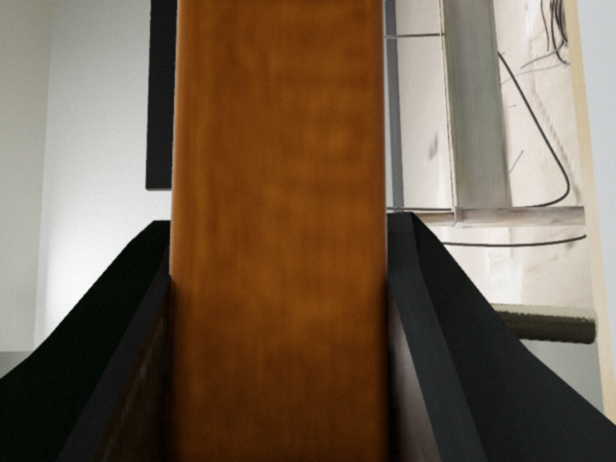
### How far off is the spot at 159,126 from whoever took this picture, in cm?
I'd say 170.5 centimeters.

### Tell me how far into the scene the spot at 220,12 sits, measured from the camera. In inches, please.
Around 2.8 inches.

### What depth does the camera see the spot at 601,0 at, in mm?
I'd estimate 362 millimeters.

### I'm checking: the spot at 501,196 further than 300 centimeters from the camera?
No

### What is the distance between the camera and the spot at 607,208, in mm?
Maybe 360 millimeters.

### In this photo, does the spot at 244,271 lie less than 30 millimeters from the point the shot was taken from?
No

